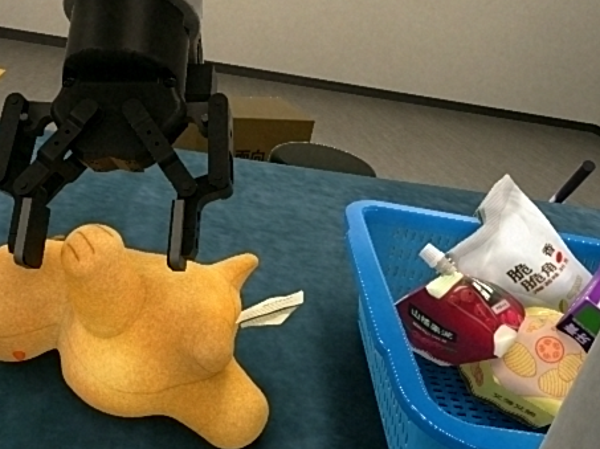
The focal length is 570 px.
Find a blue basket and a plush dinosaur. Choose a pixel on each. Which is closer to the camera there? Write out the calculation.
Blue basket: pixel (427, 440), depth ≈ 29.4 cm
Plush dinosaur: pixel (113, 341), depth ≈ 33.8 cm
Depths: 29.4 < 33.8
Closer: blue basket
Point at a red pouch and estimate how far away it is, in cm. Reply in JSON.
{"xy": [443, 333], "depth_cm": 42.9}
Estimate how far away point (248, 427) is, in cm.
34.8
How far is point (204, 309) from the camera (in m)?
0.349
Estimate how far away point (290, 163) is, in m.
1.781
